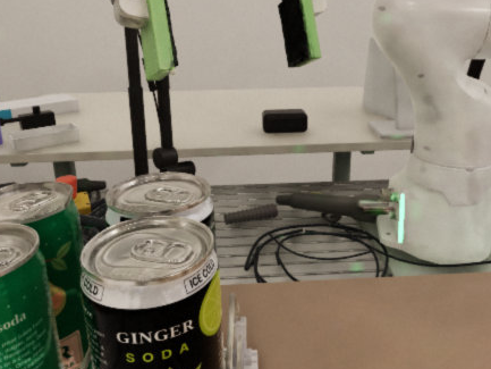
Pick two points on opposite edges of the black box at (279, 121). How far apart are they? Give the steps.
Physical size ≈ 9.9 cm
Endpoints: (262, 121), (307, 121)
Size in pixels = 307 − 262 = 45 px
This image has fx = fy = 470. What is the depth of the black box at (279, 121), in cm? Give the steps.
Distance = focal length × physical size / size in pixels = 470 × 9.9 / 45 = 103.4 cm
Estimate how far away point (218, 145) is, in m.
0.97
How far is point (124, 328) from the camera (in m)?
0.18
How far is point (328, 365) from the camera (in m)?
0.33
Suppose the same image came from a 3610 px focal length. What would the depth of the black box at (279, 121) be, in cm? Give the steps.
Distance = focal length × physical size / size in pixels = 3610 × 9.9 / 45 = 794.2 cm
